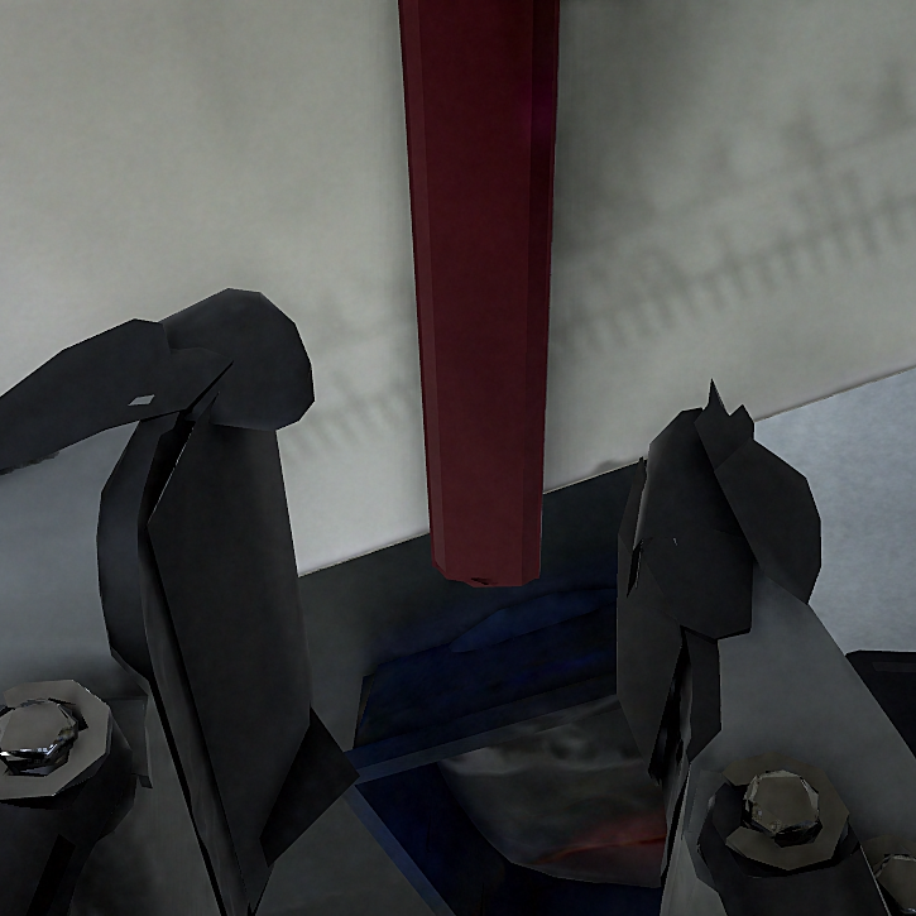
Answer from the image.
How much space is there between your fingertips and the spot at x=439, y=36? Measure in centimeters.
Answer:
4.2 cm
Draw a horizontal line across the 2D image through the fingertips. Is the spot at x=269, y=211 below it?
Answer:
no
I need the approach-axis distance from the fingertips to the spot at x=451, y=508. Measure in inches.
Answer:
0.8 in
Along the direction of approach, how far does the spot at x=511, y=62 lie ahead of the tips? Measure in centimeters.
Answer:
1.7 cm
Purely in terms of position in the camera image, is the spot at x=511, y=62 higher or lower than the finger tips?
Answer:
higher
